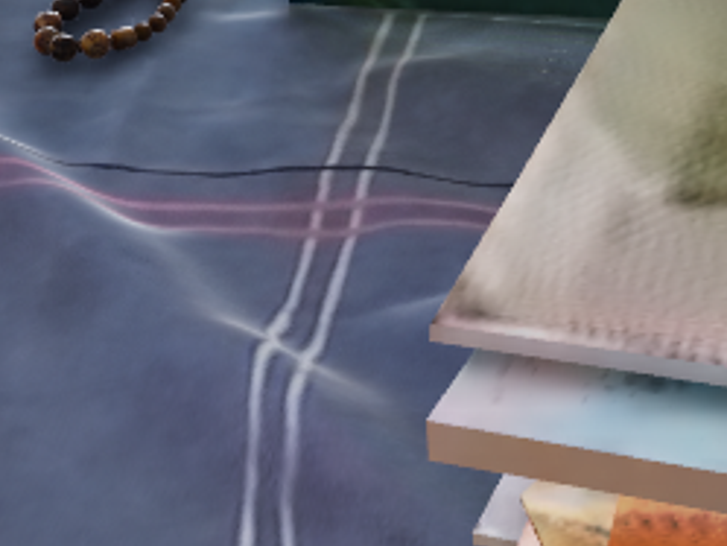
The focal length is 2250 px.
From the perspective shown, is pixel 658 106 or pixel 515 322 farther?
pixel 658 106

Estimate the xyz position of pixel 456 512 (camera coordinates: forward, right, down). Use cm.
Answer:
(58.9, 2.4, 6.3)

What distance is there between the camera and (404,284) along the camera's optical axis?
692mm

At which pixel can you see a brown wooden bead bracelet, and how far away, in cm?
(94,39), 83.2 cm

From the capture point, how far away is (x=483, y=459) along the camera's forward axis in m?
0.449

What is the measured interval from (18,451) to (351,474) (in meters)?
0.106

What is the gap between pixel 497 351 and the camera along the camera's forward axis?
467mm

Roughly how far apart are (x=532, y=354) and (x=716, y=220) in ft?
0.193

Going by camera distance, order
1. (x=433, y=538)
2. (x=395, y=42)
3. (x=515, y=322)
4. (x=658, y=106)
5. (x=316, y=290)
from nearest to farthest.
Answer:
(x=515, y=322) → (x=658, y=106) → (x=433, y=538) → (x=316, y=290) → (x=395, y=42)

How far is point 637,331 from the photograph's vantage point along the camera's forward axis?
0.455 metres

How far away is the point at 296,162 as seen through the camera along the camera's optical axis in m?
0.764

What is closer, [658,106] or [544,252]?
[544,252]

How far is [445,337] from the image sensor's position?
0.464m

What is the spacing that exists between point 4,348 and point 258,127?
0.145 meters

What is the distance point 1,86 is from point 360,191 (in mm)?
167

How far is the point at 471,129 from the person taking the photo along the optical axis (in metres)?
0.772

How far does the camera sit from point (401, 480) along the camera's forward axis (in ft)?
1.948

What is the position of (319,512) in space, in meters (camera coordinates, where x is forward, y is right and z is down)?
(0.591, -0.011, 0.063)
